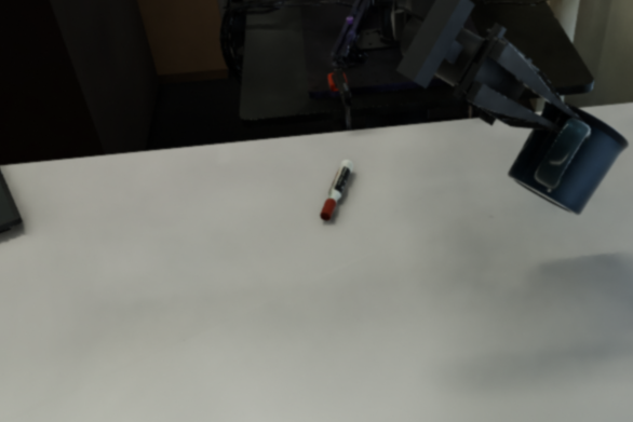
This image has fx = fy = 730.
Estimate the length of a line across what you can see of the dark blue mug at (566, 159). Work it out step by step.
Real span ≈ 11.1 cm
Endpoints: (545, 199), (591, 114)
Apparent span = sqrt((591 - 545)^2 + (199 - 114)^2) = 97 px
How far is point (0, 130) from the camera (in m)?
2.013
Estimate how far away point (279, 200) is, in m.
1.016
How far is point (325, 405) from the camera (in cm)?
76.4
